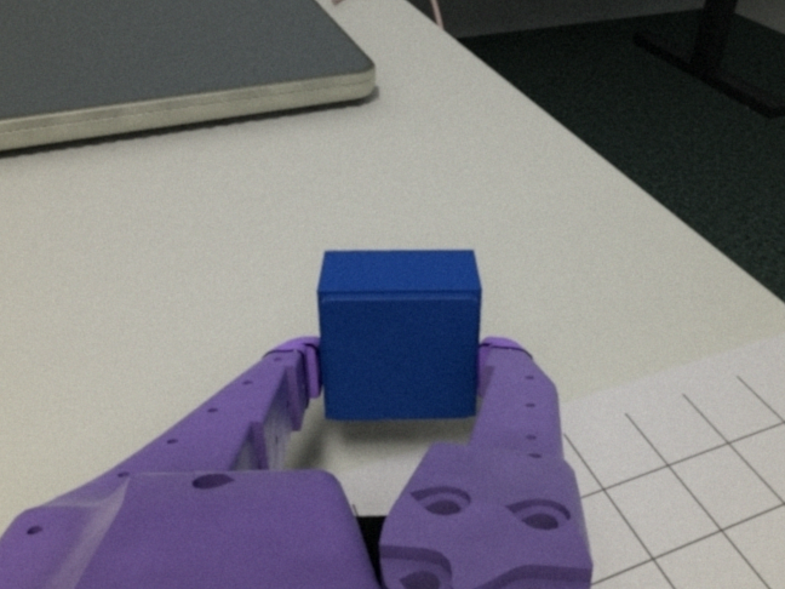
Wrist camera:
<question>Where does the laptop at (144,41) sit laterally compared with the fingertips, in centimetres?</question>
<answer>Left by 11.8 cm.</answer>
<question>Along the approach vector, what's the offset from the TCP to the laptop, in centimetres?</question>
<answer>Roughly 20.1 cm.</answer>
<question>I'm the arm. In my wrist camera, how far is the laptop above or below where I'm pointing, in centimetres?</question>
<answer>Up by 4.5 cm.</answer>
